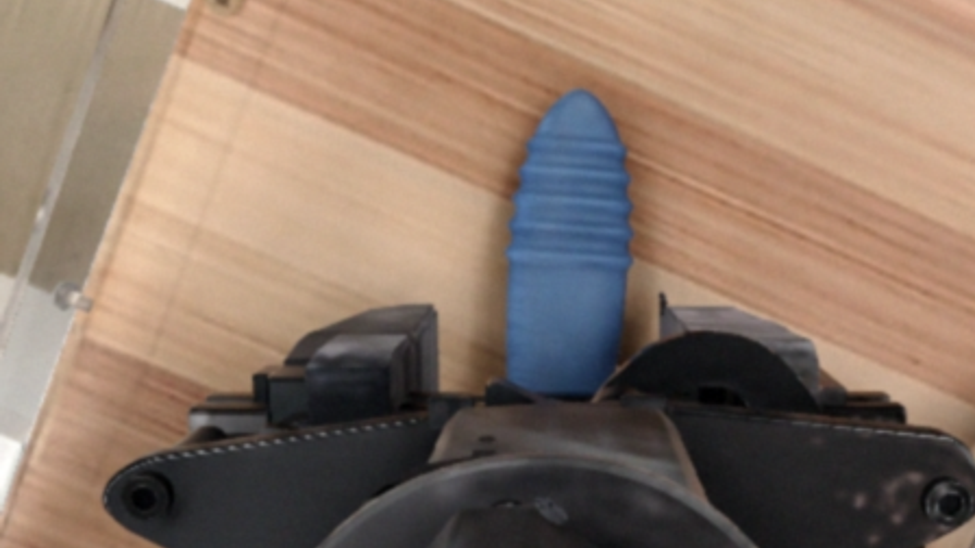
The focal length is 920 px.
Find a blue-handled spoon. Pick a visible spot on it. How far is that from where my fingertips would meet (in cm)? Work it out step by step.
Where the fingertips would meet: at (550, 359), depth ≈ 17.0 cm
Blue-handled spoon: at (547, 225), depth ≈ 16.6 cm
Forward = object depth - fingertip depth = 16.6 - 17.0 = -0.4 cm
Right of the fingertips ≈ -0.1 cm
Down from the fingertips ≈ -2.5 cm
Straight-line distance = √(forward² + right² + down²) = √((-0.4)² + (-0.1)² + (-2.5)²) = 2.5 cm
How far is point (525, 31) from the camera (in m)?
0.175
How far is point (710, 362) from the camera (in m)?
0.112
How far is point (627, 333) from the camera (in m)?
0.183
